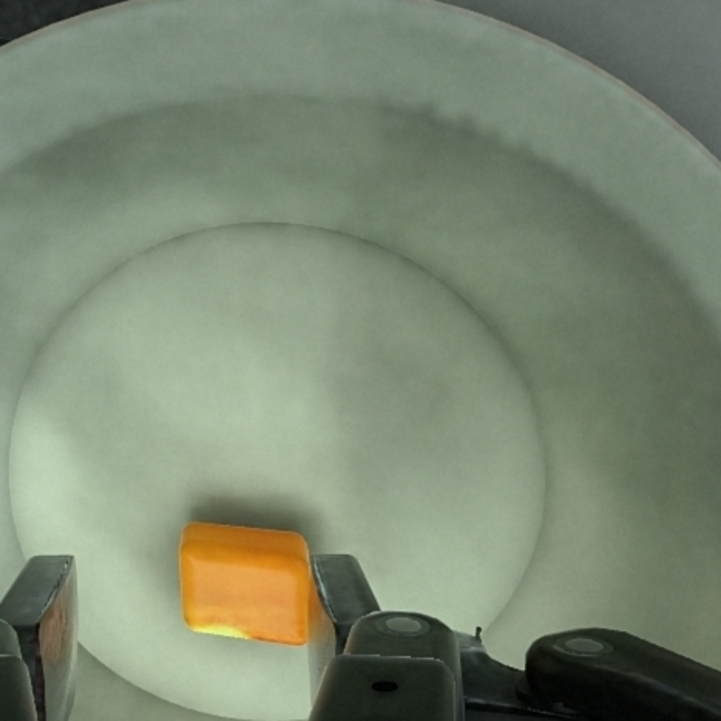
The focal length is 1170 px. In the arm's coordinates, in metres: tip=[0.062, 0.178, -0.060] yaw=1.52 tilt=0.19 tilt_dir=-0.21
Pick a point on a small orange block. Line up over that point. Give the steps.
Small orange block: at (221, 584)
Where the gripper would land: (190, 585)
Error right in the picture ≈ 0.005 m
Error up in the picture ≈ 0.000 m
Picture right, in the arm's axes = (cos(yaw), sin(yaw)) = (cos(1.52), sin(1.52)) = (0.051, 0.999)
Picture up, in the arm's axes = (-sin(yaw), cos(yaw)) = (-0.999, 0.051)
Move = error right · picture right + error up · picture up = 0.005 · (0.051, 0.999) + 0.000 · (-0.999, 0.051) = (0.000, 0.005) m
Target = tip + move = (0.062, 0.178) + (0.000, 0.005) = (0.062, 0.183) m
Length of the move = √(0.000² + 0.005²) = 0.005 m
Already lined up (within 0.02 m)? 0.005 < 0.02, so yes
